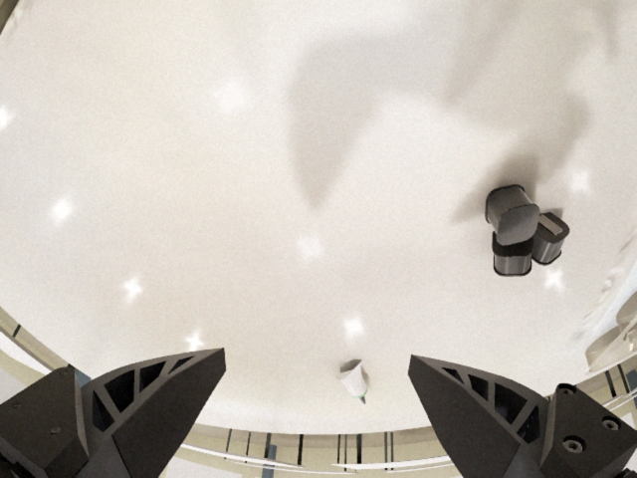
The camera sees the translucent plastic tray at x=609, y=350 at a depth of 22.5 cm.
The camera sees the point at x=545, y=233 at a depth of 13.3 cm.
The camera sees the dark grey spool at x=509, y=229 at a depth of 13.1 cm.
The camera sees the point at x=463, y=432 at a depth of 6.4 cm.
